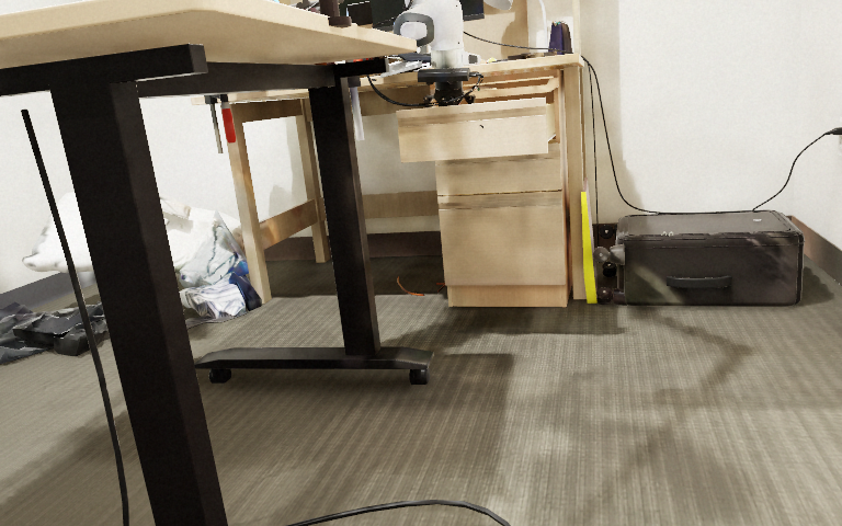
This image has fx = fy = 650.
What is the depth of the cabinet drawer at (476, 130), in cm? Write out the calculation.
Real size ≈ 13.5 cm
Edge pixels: (474, 104), (479, 157)
Apparent size = sqrt((479 - 474)^2 + (157 - 104)^2) = 53 px
Depth = focal length * real size / apparent size = 650 * 13.5 / 53 = 165.6 cm
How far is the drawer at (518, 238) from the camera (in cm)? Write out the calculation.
Real size ≈ 38.5 cm
Edge pixels: (441, 242), (563, 236)
Apparent size = sqrt((563 - 441)^2 + (242 - 236)^2) = 122 px
Depth = focal length * real size / apparent size = 650 * 38.5 / 122 = 205.1 cm
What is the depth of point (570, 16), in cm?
248.7
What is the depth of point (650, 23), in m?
2.42
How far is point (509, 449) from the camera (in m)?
1.28
